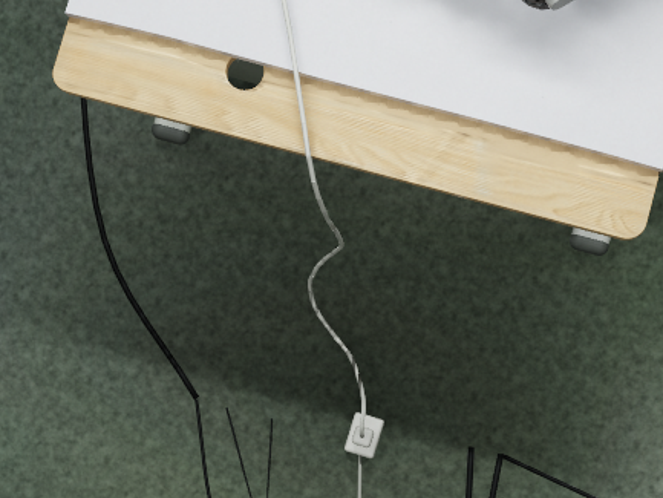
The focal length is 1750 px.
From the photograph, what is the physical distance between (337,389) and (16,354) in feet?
1.724

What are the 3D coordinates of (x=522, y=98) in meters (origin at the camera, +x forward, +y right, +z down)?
(2.243, 0.246, -0.193)

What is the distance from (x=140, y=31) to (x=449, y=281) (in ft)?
2.474

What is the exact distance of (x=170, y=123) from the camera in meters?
2.850

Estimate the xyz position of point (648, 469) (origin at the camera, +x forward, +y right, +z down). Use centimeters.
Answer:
(274.7, 49.9, 34.7)

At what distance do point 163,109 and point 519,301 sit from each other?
0.772 meters

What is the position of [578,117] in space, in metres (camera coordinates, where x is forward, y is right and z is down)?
(2.234, 0.316, -0.169)

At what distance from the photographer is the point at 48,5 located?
2935 millimetres

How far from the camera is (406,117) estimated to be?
227.2cm

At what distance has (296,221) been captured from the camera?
2849mm

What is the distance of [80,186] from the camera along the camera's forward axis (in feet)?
9.466

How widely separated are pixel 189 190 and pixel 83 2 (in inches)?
24.17

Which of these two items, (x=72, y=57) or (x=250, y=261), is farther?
(x=250, y=261)

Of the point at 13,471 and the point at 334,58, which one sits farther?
the point at 13,471

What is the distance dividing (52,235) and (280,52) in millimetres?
752

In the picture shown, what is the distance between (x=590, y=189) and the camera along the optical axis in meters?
2.240

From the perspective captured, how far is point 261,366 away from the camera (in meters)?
2.819

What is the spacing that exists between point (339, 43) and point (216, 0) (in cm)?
17.2

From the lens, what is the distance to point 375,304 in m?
2.819

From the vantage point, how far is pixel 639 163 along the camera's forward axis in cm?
222.2
